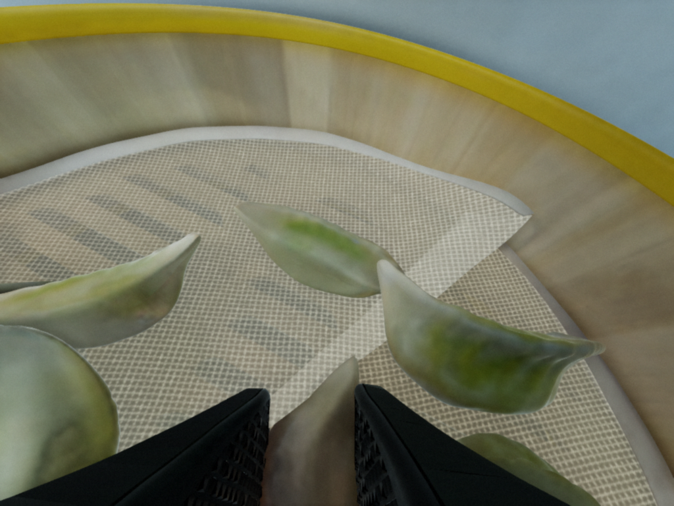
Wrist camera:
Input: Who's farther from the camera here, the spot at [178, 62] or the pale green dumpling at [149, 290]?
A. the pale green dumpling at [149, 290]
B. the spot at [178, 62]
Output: B
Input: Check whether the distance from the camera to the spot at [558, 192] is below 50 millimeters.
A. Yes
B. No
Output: B
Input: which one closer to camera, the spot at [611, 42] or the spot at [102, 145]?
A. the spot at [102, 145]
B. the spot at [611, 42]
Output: B
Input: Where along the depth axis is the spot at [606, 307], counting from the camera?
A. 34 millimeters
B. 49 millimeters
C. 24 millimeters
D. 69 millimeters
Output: D
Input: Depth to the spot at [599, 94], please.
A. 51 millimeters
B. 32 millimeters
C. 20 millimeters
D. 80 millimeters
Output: D
